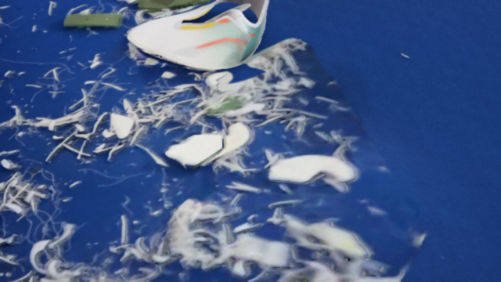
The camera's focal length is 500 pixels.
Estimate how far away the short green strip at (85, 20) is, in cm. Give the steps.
Actual span ≈ 12.3 cm
Opposite edges: (65, 20), (119, 20)
Span in pixels = 119 - 65 = 54 px
Depth = focal length · actual span / span in pixels = 500 · 12.3 / 54 = 113.9 cm
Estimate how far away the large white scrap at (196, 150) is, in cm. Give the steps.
Actual span ≈ 10.0 cm
Opposite edges: (173, 161), (222, 139)
Span in pixels = √((222 - 173)² + (161 - 139)²) = 54 px
Depth = focal length · actual span / span in pixels = 500 · 10.0 / 54 = 92.6 cm
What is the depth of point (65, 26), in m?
1.15
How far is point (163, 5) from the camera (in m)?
1.24
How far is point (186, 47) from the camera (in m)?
1.07
